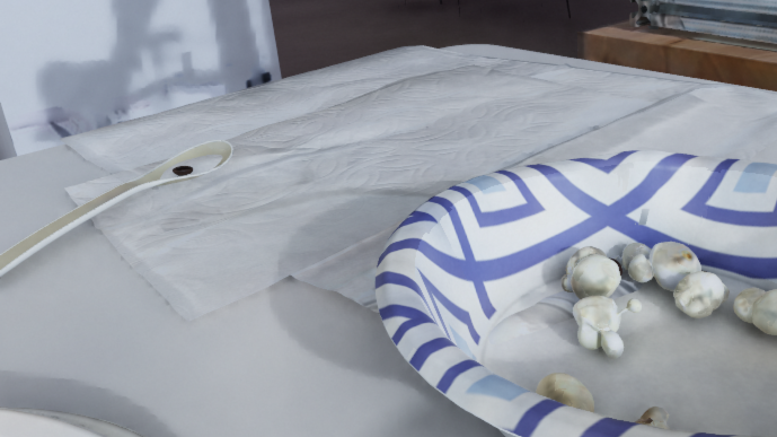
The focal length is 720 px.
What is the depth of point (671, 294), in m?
0.228
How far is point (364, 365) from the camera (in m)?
0.212
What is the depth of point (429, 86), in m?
0.473
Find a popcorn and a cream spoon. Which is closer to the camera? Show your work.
Popcorn: at (591, 320), depth ~ 20.1 cm
Cream spoon: at (47, 236), depth ~ 29.5 cm
Depths: 20.1 < 29.5
Closer: popcorn
